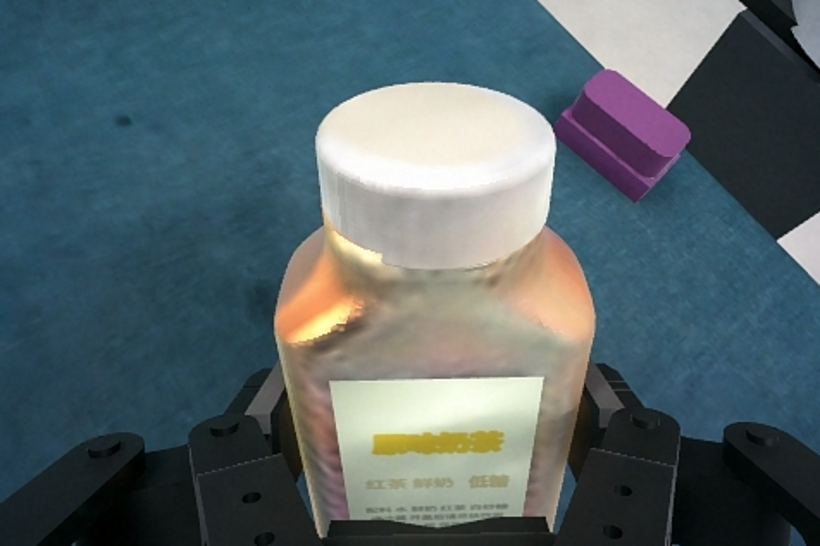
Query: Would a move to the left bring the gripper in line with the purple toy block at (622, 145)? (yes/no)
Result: No.
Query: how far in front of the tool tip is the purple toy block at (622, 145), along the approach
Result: 6.5 in forward.
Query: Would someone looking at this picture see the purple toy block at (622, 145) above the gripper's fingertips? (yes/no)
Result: Yes.
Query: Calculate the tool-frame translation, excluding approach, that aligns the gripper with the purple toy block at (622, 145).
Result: 3.9 in right, 2.1 in up.
